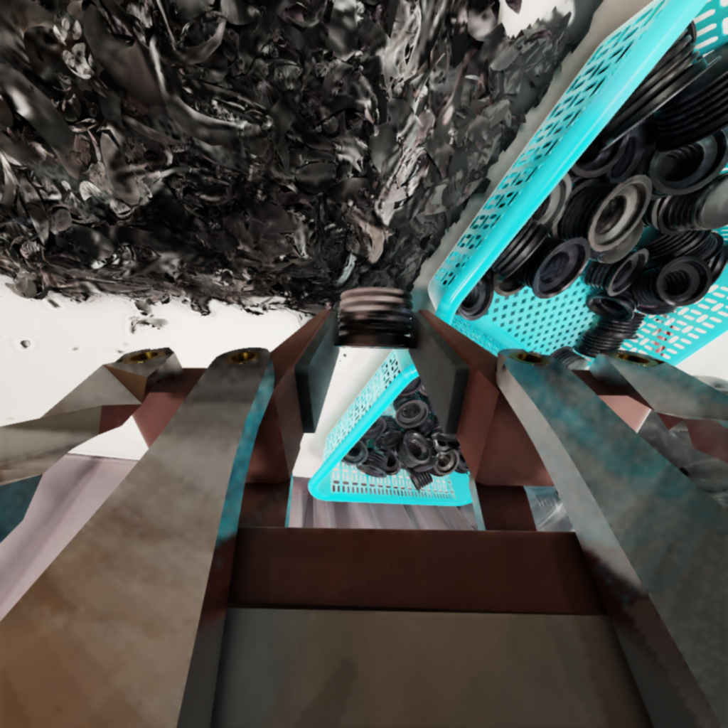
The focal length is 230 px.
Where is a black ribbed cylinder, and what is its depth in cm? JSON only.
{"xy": [379, 308], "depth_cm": 8.8}
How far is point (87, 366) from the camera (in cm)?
17.6
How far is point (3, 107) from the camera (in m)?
0.077
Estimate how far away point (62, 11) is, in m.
0.063
